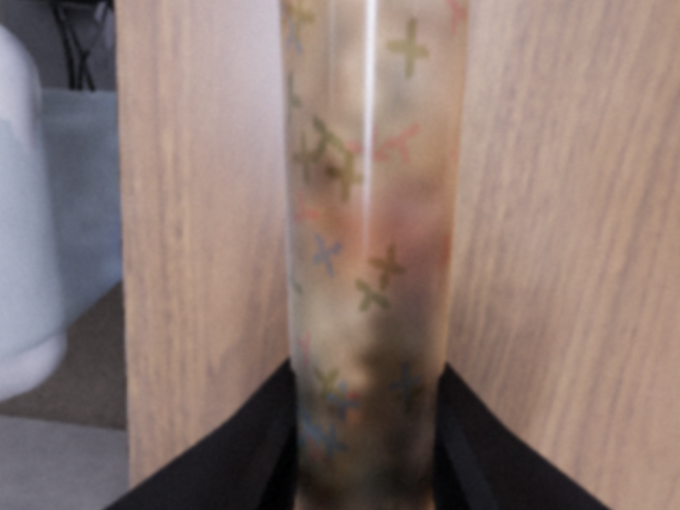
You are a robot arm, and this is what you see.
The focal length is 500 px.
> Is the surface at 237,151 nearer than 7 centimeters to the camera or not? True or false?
False
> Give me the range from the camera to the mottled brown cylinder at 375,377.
Roughly 9.0 centimeters
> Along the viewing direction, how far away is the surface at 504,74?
Roughly 15.5 centimeters
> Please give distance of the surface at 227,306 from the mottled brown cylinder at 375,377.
Roughly 10.6 centimeters
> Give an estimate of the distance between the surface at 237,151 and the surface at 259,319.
Roughly 6.1 centimeters
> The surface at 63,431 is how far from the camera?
Roughly 124.3 centimeters
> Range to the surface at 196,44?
Roughly 15.7 centimeters
